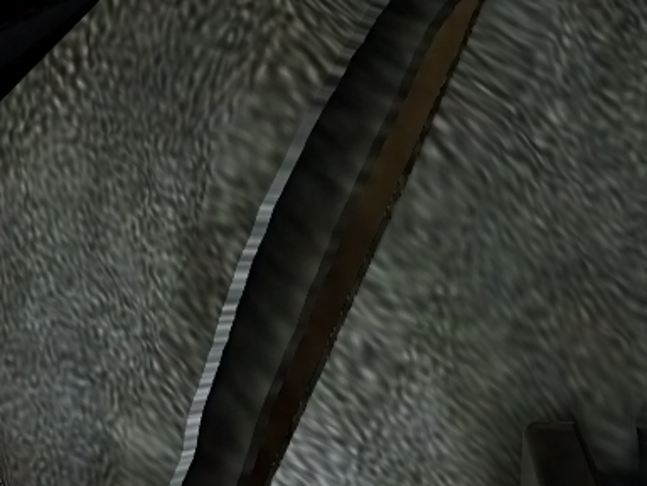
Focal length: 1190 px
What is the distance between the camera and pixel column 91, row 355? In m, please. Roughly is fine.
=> 0.21 m.
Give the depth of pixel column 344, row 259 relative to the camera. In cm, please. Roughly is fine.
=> 36 cm.
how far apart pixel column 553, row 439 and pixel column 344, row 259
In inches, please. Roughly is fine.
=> 8 in.
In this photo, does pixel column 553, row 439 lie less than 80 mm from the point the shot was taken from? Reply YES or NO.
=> NO.
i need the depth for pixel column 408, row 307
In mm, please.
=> 181 mm.
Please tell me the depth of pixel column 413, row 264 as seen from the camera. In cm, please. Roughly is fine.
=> 18 cm.
